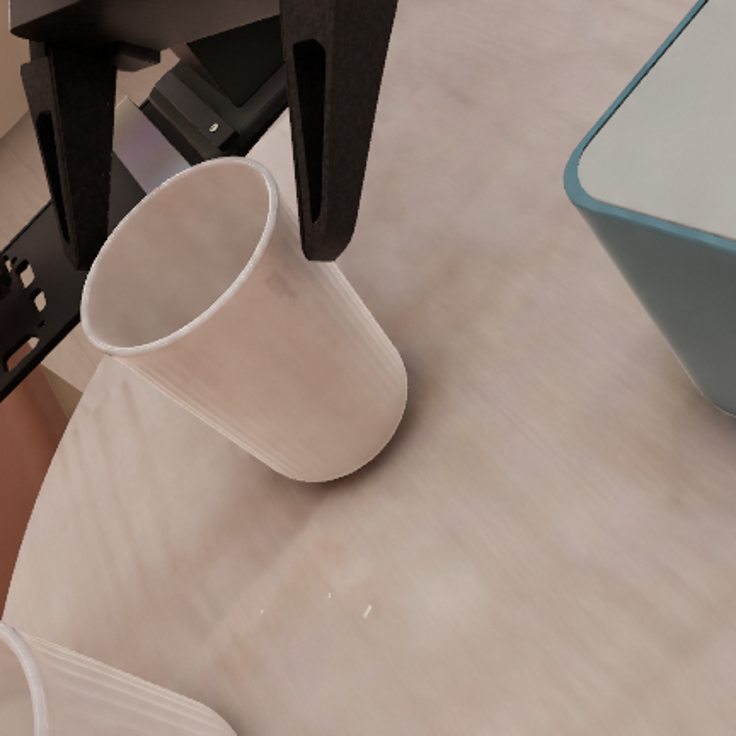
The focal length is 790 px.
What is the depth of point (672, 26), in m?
0.32
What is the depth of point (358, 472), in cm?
28.4
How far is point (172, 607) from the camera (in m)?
0.30
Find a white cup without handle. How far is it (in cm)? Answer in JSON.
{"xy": [297, 382], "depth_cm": 23.7}
